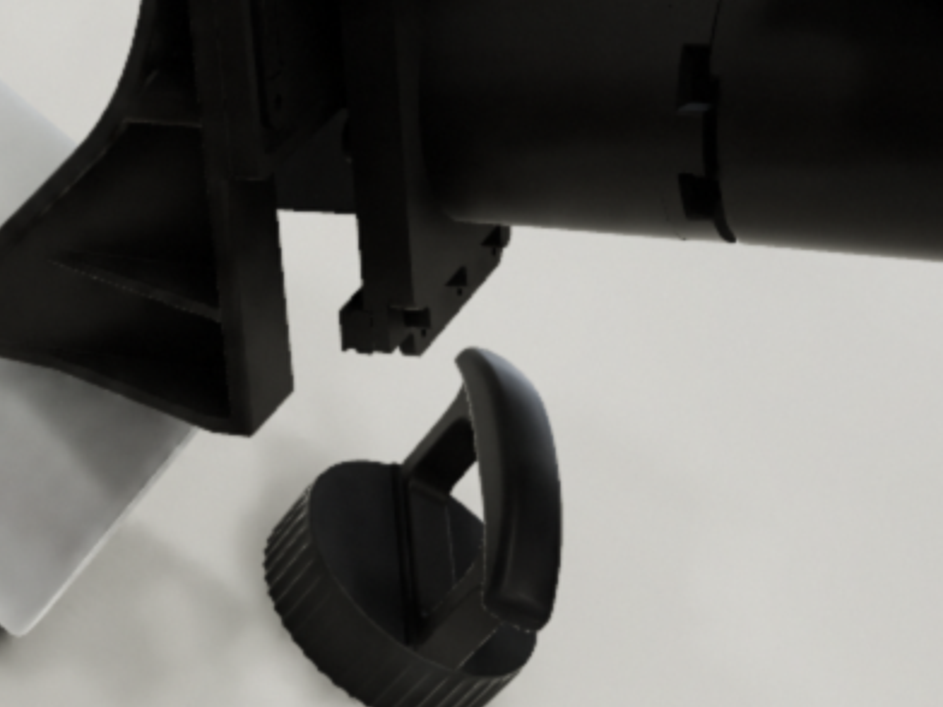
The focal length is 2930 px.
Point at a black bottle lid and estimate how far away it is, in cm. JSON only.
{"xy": [451, 643], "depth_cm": 68.8}
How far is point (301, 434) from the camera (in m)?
0.765
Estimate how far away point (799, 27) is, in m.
0.507
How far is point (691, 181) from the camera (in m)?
0.530
